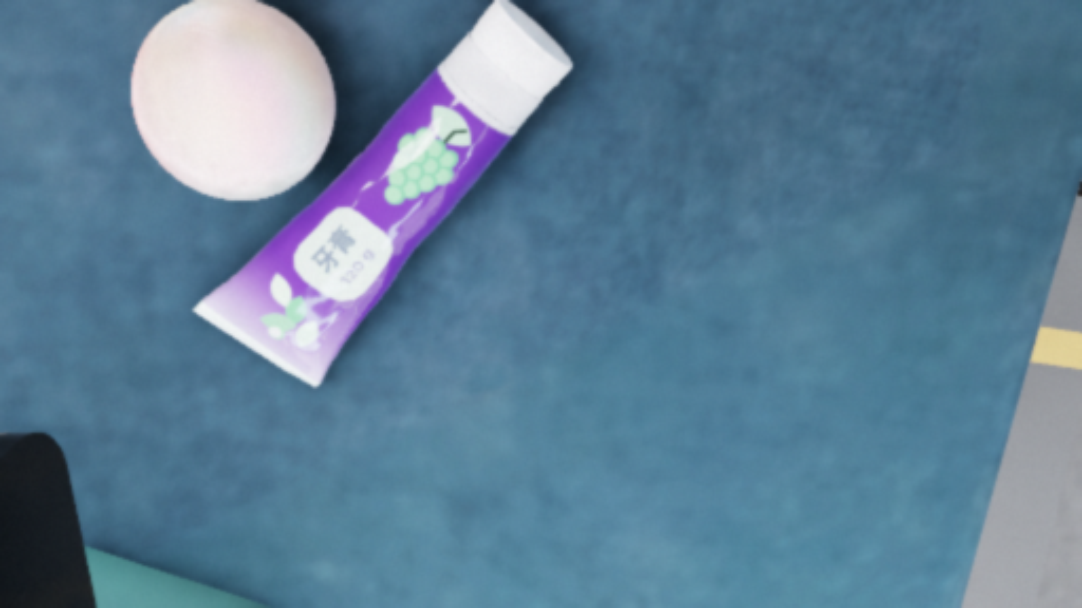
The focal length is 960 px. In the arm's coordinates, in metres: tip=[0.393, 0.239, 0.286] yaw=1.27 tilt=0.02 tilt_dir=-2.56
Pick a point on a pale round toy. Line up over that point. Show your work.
Pale round toy: pixel (210, 70)
Going straight down, the gripper lands at: (583, 62)
Gap right in the picture ≈ -0.110 m
Gap up in the picture ≈ 0.005 m
Picture right, in the arm's axes = (cos(yaw), sin(yaw)) = (cos(1.27), sin(1.27)) = (0.296, 0.955)
Picture up, in the arm's axes = (-sin(yaw), cos(yaw)) = (-0.955, 0.296)
Move = gap right · picture right + gap up · picture up = -0.110 · (0.296, 0.955) + 0.005 · (-0.955, 0.296) = (-0.037, -0.104) m
Goal = tip + move = (0.393, 0.239) + (-0.037, -0.104) = (0.356, 0.135) m
Distance to move = √((-0.037)² + (-0.104)²) = 0.110 m
Already lined up (within 0.02 m)? 0.110 ≥ 0.02, so no
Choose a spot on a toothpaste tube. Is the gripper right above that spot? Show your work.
Toothpaste tube: pixel (364, 229)
Going straight down, the gripper lands at: (583, 62)
Gap right in the picture ≈ -0.075 m
Gap up in the picture ≈ -0.054 m
Picture right, in the arm's axes = (cos(yaw), sin(yaw)) = (cos(1.27), sin(1.27)) = (0.296, 0.955)
Picture up, in the arm's axes = (-sin(yaw), cos(yaw)) = (-0.955, 0.296)
Move = gap right · picture right + gap up · picture up = -0.075 · (0.296, 0.955) + (-0.054) · (-0.955, 0.296) = (0.029, -0.088) m
Goal = tip + move = (0.393, 0.239) + (0.029, -0.088) = (0.422, 0.151) m
Distance to move = √(0.029² + (-0.088)²) = 0.093 m
Lined up (within 0.02 m)? 0.093 ≥ 0.02, so no
